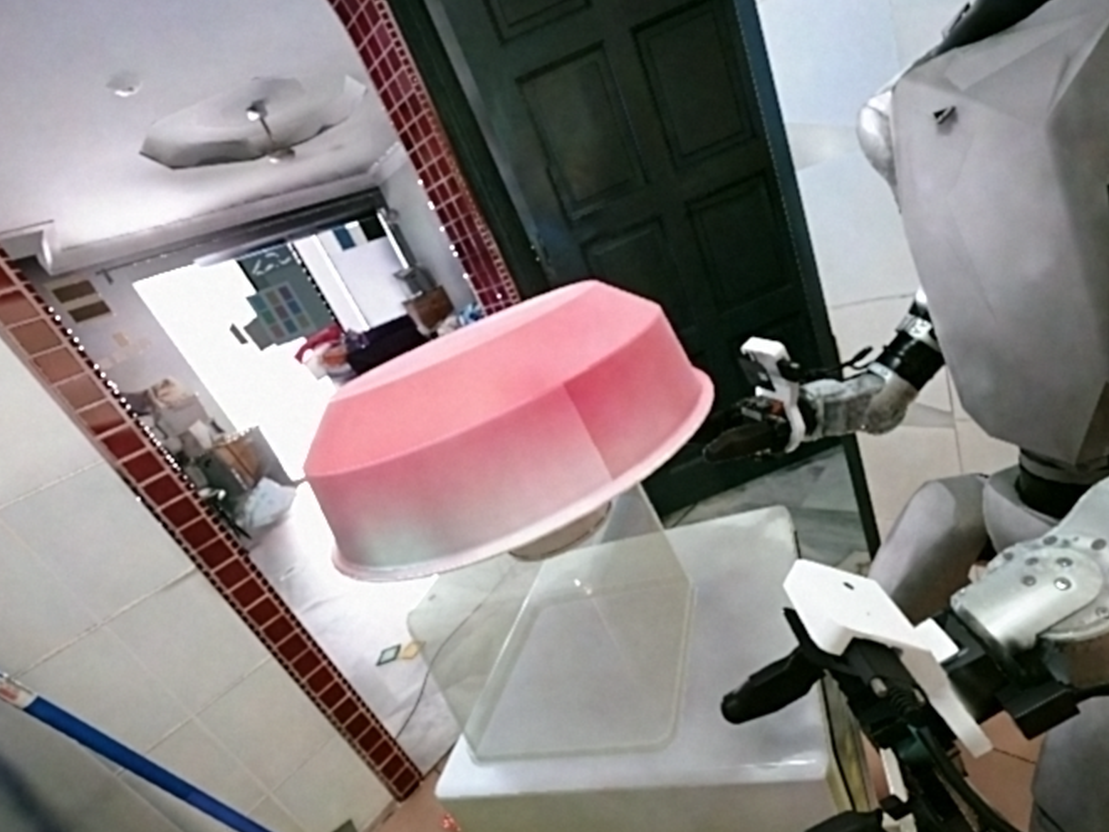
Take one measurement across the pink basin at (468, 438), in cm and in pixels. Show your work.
Physical size: about 22.3 cm
Edges: (321, 513), (683, 352)
Size in the image = sqrt((683 - 321)^2 + (513 - 352)^2) = 396 px
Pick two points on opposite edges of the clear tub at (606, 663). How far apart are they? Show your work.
Physical size: about 21.9 cm
Edges: (449, 711), (696, 597)
Size in the image = sqrt((696 - 449)^2 + (711 - 597)^2) = 272 px
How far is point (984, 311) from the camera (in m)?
0.382
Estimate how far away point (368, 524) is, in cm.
28.3
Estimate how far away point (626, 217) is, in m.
1.609
